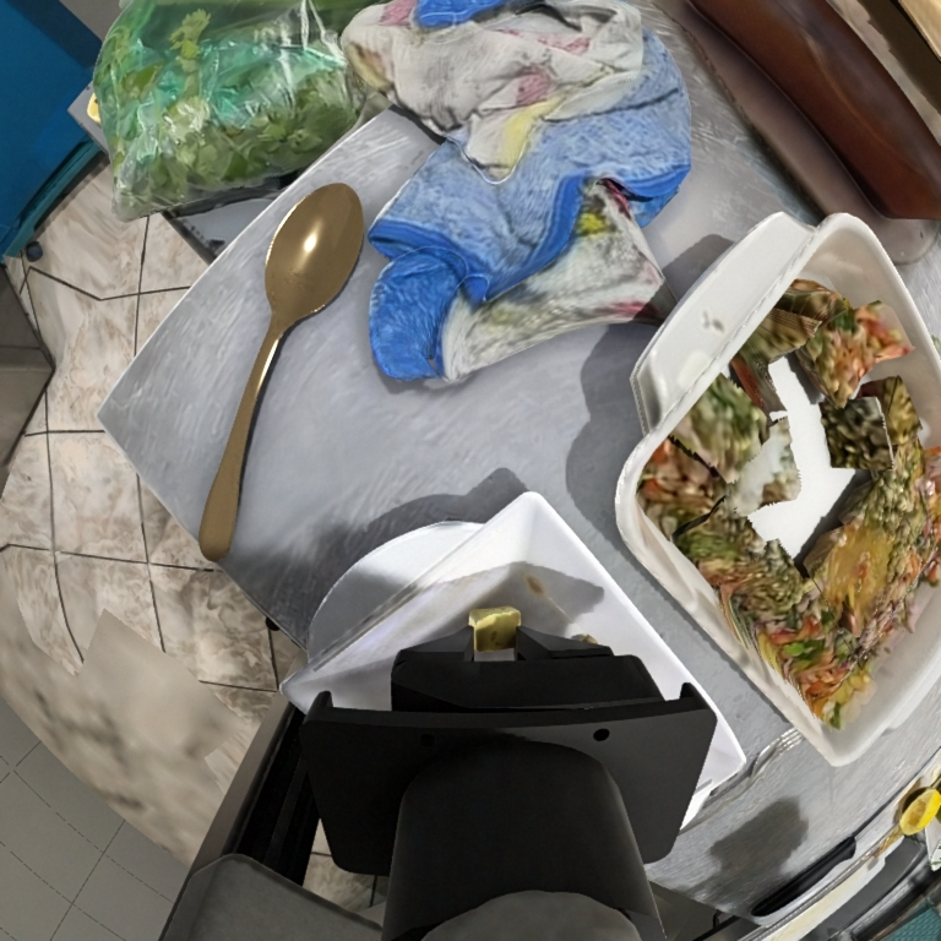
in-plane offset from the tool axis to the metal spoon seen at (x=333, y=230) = 7.0 centimeters to the left, 17.8 centimeters up.
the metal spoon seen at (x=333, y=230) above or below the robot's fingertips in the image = Above.
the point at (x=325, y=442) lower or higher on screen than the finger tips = Higher.
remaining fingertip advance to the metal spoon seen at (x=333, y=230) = 1.3 centimeters.
